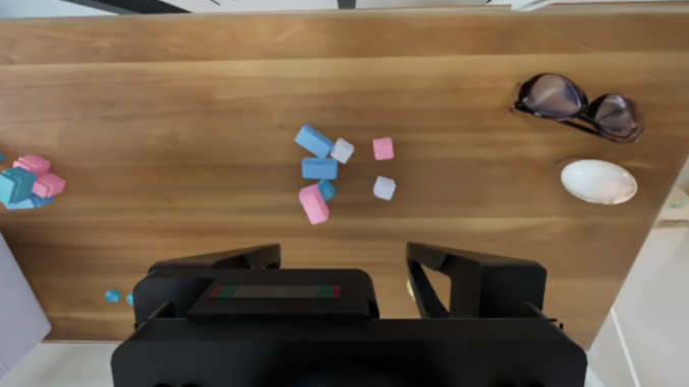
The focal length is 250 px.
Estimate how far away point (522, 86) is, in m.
0.261
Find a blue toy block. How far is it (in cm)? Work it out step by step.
Location: (330, 169)
Endpoints: (302, 168), (336, 168)
Size in pixels = 336 - 302 = 34 px
Physical size ~ 3.9 cm
Depth = focal length * physical size / size in pixels = 250 * 3.9 / 34 = 28.7 cm
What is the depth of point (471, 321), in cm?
5.8
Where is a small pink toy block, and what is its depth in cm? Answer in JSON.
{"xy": [45, 184], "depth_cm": 30.3}
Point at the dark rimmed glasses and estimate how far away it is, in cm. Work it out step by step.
Location: (541, 95)
Endpoints: (520, 86), (644, 127)
Size in pixels = sqrt((644 - 520)**2 + (127 - 86)**2) = 131 px
Physical size ~ 12.7 cm
Depth = focal length * physical size / size in pixels = 250 * 12.7 / 131 = 24.2 cm
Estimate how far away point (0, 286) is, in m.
0.351
